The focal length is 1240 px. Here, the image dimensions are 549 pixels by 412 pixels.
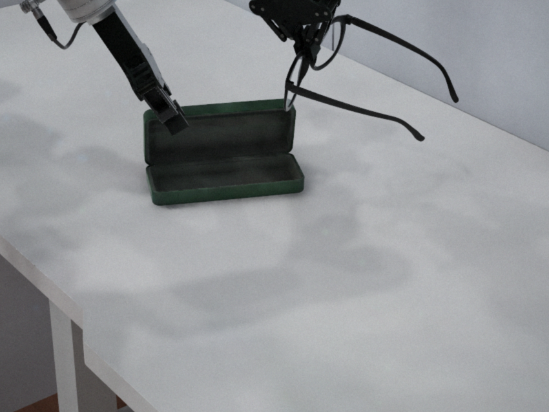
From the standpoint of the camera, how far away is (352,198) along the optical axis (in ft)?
4.235

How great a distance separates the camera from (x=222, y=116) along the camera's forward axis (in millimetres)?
1312

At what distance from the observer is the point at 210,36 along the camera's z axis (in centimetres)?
170.0

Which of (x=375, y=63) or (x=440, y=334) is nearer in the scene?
(x=440, y=334)

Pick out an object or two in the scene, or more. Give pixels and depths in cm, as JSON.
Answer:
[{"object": "black glasses", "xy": [299, 62], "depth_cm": 123.9}, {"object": "green glasses case", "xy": [248, 163], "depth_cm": 133.9}]

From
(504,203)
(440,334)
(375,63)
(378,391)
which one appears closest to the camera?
(378,391)

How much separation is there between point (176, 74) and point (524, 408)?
0.754m

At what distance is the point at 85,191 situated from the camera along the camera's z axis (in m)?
1.300

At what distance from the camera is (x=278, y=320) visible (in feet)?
3.582

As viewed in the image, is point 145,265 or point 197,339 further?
point 145,265

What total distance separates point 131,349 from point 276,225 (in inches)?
9.74

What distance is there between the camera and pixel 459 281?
1.152 metres

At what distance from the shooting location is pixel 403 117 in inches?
57.89

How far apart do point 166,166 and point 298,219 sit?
164 millimetres

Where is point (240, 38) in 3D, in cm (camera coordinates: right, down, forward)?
(-4.6, -22.9, 169.4)

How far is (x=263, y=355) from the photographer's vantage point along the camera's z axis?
3.431ft

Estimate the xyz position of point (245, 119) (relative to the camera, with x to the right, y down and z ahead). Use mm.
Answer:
(-31, -92, 1322)

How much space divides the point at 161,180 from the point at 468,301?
1.224 ft
